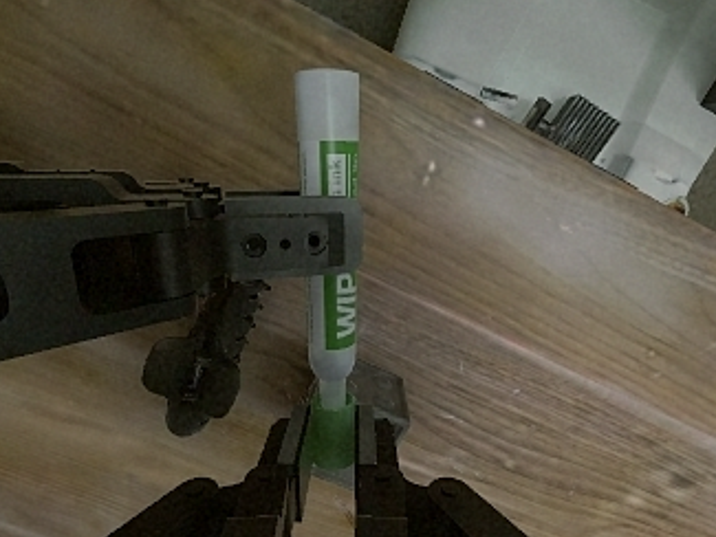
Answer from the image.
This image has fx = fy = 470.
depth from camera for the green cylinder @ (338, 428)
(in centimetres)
15.6 centimeters

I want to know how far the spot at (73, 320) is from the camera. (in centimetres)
8.9 centimeters

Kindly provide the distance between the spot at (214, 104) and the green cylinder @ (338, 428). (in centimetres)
18.4 centimeters

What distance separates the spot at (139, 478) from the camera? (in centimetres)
31.2 centimeters

